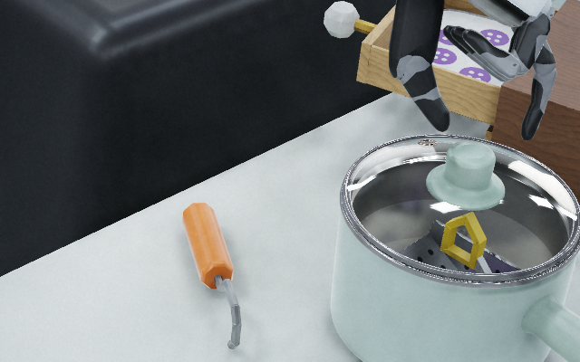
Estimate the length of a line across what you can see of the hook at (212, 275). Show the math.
True span ≈ 2.3 cm
Opposite edges: (200, 280), (233, 269)
Span in the image = √((233 − 200)² + (280 − 269)²) = 35 px
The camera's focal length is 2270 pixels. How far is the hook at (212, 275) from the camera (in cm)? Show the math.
Distance from the camera = focal length × true span ÷ span in the image = 2270 × 2.3 ÷ 35 = 149.2 cm
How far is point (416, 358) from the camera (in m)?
1.438
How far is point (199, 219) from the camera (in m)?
1.547
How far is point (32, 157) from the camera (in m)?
1.884
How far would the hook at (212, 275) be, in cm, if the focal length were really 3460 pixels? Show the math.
Distance from the camera = focal length × true span ÷ span in the image = 3460 × 2.3 ÷ 35 = 227.4 cm
